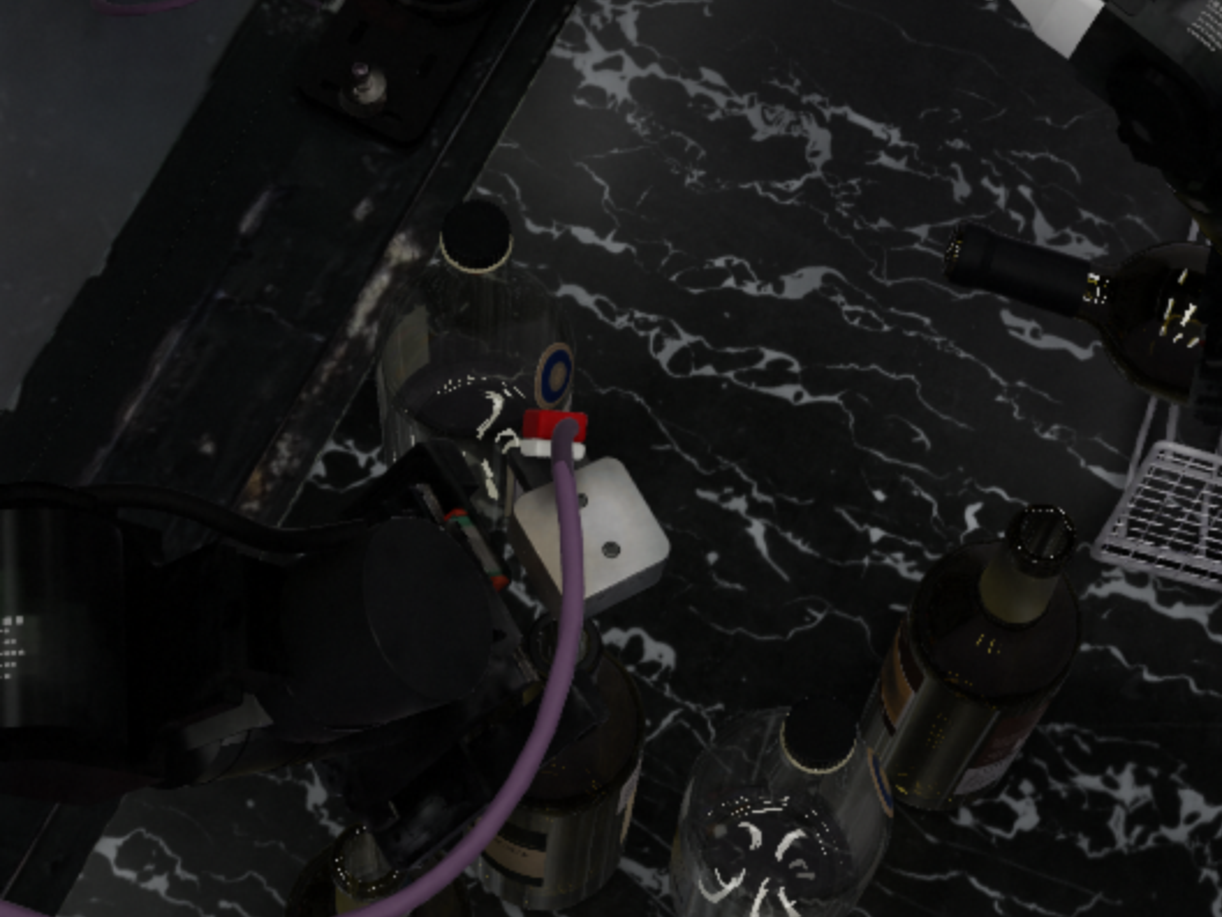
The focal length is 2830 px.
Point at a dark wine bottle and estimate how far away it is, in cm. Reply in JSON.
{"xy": [984, 644], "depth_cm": 117.8}
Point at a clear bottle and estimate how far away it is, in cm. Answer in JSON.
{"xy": [776, 816], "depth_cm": 116.3}
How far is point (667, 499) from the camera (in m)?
1.408
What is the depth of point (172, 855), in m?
1.304
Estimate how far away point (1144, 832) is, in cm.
137.1
